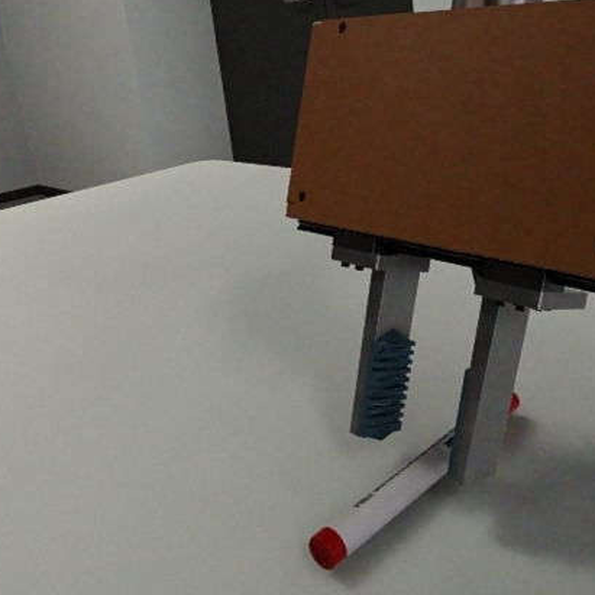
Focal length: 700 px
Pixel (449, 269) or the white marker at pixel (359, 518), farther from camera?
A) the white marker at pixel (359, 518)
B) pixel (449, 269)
B
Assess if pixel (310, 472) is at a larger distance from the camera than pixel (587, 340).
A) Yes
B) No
B
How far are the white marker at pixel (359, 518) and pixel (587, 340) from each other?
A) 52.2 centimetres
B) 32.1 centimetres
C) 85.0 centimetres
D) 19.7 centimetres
D
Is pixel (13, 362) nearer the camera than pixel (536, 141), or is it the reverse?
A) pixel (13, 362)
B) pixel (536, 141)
B
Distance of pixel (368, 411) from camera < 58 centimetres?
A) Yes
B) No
A
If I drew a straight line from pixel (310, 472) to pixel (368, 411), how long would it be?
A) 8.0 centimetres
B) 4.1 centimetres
B
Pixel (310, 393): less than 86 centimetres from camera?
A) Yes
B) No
A
